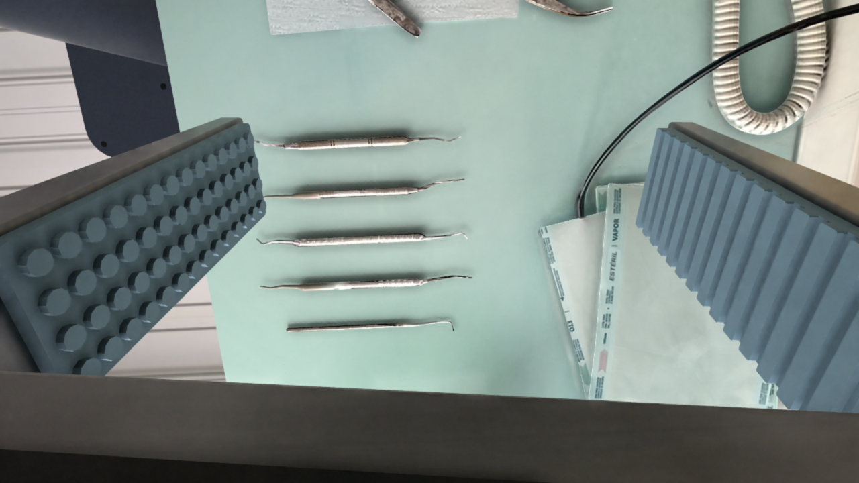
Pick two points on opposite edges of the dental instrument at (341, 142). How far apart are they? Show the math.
Actual span: about 15.2 cm
Opposite edges: (265, 145), (455, 139)
Span in pixels = sqrt((455 - 265)^2 + (145 - 139)^2) = 190 px
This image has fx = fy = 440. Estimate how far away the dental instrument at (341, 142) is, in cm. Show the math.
Depth = focal length * actual span / span in pixels = 440 * 15.2 / 190 = 35.2 cm
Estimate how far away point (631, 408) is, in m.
0.024
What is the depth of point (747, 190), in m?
0.063
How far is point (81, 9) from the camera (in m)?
0.501
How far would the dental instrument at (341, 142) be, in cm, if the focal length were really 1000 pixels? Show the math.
Depth = focal length * actual span / span in pixels = 1000 * 15.2 / 190 = 80.0 cm
